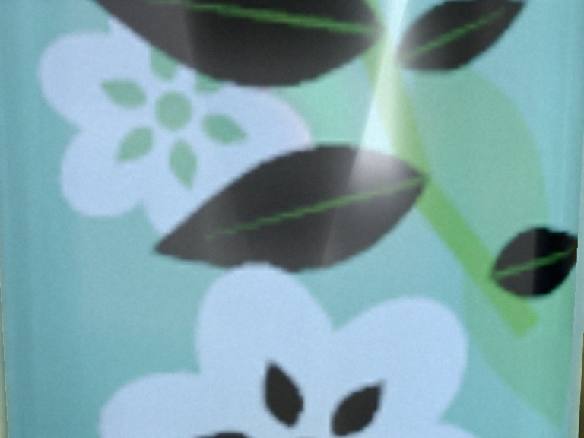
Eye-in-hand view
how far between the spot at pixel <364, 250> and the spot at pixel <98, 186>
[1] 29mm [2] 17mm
[1] 29mm

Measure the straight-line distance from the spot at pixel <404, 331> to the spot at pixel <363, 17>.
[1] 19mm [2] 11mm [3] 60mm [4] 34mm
[4] 34mm

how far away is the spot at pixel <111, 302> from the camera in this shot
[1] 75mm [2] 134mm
[1] 75mm

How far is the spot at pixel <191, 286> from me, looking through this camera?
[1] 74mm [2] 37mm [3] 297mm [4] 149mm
[1] 74mm

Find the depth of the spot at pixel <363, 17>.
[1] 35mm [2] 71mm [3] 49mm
[2] 71mm

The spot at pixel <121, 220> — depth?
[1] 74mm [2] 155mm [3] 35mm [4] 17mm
[1] 74mm

